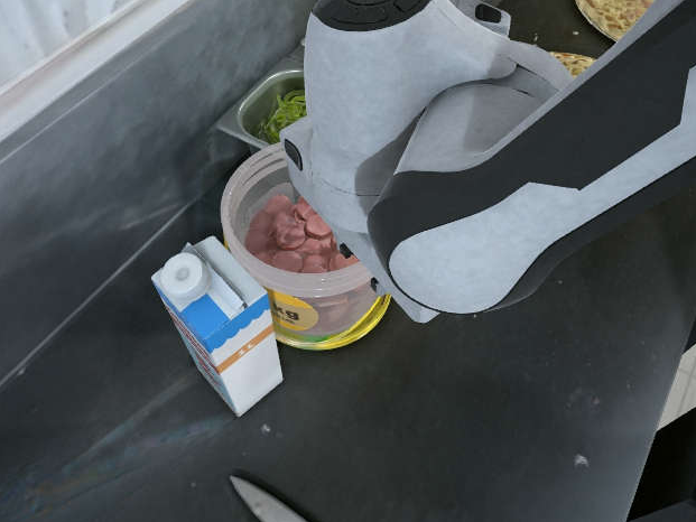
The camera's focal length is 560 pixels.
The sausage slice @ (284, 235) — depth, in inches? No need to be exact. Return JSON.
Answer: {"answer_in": 26}
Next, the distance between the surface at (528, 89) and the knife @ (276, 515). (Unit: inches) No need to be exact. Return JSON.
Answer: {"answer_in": 18}
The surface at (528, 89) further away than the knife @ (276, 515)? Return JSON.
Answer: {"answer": false}
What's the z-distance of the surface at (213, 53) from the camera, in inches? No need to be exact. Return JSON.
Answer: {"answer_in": 27}
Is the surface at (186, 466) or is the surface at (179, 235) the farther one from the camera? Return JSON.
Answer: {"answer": "surface at (179, 235)"}
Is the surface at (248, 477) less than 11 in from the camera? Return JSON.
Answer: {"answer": false}
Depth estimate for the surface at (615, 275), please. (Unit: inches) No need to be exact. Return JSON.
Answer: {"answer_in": 29}
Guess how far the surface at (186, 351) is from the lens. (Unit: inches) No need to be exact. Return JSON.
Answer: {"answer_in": 26}
